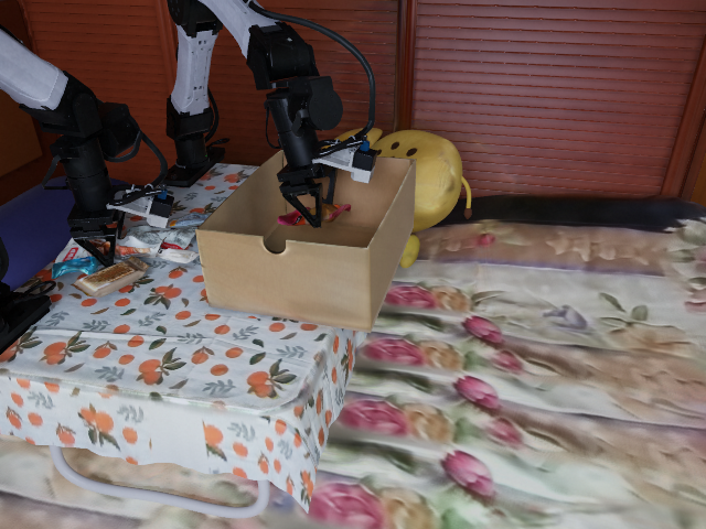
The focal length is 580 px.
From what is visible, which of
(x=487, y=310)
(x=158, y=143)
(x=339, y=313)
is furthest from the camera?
(x=158, y=143)

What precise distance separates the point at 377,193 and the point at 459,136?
25.48 inches

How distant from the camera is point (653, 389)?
106.0 cm

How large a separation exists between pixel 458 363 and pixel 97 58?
1368 millimetres

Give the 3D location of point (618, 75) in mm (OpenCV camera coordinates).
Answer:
(633, -452, 1395)

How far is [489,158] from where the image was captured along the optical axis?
156.8 cm

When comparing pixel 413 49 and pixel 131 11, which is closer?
pixel 413 49

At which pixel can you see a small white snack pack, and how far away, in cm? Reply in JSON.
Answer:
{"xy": [175, 256], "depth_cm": 93.5}

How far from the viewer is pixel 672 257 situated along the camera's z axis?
1.360 meters

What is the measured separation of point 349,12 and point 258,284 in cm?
100.3

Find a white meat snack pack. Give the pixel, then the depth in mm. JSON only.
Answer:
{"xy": [124, 247], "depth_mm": 948}

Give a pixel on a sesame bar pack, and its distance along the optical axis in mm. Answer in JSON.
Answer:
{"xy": [96, 282], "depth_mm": 860}

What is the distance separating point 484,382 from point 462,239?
478mm

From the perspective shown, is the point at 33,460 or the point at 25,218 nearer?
the point at 33,460

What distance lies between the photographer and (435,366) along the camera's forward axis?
1.135 metres

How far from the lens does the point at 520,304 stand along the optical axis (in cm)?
128.2

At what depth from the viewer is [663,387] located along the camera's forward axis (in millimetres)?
1064

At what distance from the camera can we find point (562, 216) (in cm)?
149.3

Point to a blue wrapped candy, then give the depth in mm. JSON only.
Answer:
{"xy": [64, 267], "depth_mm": 911}

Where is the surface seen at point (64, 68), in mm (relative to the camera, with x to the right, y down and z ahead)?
(-870, -590, 1763)

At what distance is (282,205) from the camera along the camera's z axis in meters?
1.053
